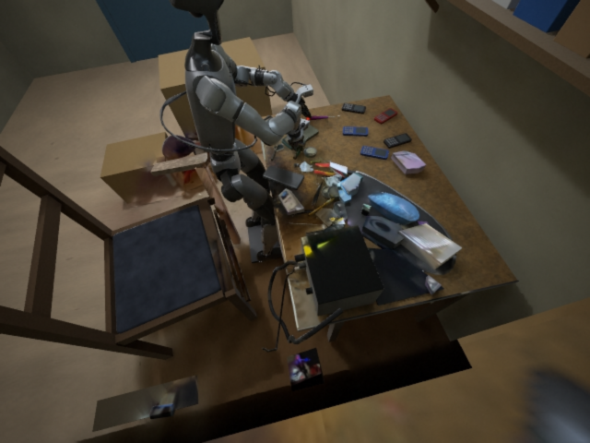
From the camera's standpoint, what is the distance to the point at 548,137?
0.65 m

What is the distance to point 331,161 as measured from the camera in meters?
1.08

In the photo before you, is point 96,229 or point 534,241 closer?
point 534,241

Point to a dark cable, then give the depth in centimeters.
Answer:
[330, 318], 63.4 centimeters

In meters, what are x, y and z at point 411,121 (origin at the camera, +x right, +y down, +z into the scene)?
(0.550, -0.471, 1.214)

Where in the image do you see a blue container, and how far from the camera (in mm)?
(381, 203), 874 mm

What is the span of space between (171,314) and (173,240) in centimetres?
33.3

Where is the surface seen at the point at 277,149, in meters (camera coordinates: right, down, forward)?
(-0.079, -0.314, 1.131)

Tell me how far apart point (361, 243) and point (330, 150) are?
53.7 centimetres

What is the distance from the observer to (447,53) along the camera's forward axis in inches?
36.00

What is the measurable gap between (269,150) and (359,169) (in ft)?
1.30

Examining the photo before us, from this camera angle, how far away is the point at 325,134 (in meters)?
1.17

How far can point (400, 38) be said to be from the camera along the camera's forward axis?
115.7cm

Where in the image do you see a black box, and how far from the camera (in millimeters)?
(337, 251), 709 millimeters

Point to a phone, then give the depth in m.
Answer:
(369, 153), 1.068 m

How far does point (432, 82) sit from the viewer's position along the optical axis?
1018mm

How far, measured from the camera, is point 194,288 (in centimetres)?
105.0

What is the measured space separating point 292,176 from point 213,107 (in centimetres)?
40.5

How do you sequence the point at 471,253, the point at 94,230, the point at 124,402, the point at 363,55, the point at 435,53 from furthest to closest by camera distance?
1. the point at 363,55
2. the point at 94,230
3. the point at 435,53
4. the point at 471,253
5. the point at 124,402

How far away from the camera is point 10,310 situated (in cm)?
64.3

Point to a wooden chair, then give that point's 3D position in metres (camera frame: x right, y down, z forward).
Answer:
[150,263], at (-0.630, 0.183, 1.124)

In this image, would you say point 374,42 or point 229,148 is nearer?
point 229,148
